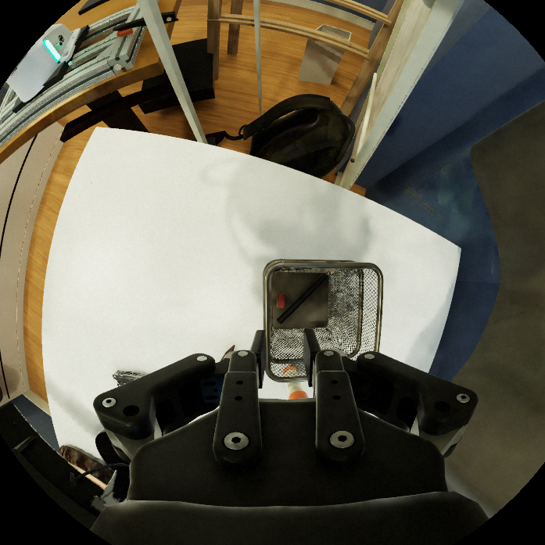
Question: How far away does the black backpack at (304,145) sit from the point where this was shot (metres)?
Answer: around 0.650 m

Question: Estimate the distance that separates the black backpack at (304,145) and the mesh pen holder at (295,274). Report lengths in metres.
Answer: around 0.562 m

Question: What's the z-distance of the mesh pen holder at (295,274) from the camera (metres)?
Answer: around 0.275 m

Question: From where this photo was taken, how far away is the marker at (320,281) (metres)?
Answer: around 0.268 m

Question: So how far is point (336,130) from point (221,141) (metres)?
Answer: around 0.651 m

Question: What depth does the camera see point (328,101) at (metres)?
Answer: around 0.570 m

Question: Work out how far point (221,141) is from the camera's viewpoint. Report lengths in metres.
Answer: around 0.990 m

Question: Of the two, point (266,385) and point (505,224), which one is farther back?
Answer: point (266,385)

